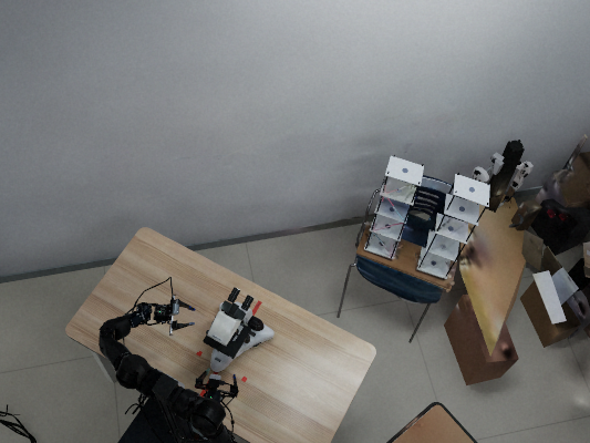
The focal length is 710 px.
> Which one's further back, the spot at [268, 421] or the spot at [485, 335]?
spot at [485, 335]
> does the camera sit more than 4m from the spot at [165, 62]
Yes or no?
no
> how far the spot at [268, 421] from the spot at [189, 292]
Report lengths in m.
0.65
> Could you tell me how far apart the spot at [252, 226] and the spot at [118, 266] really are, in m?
0.96
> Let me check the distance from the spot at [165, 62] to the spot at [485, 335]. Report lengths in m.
1.90
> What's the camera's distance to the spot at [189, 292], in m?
3.08
